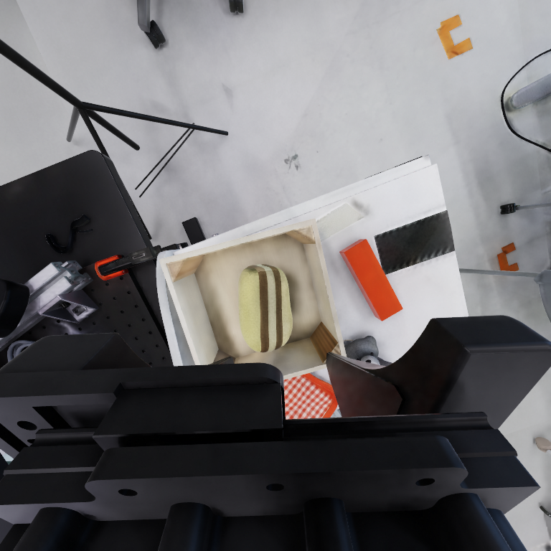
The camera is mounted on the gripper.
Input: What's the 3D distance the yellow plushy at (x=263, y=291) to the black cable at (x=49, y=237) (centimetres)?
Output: 38.4
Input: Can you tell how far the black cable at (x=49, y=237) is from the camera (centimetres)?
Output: 34.1
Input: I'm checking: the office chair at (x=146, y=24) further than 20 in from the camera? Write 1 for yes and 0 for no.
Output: 1
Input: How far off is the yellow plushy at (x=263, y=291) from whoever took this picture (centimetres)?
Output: 19.1
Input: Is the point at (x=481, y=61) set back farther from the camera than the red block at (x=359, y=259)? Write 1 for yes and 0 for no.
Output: 1
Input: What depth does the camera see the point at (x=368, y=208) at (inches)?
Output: 9.4
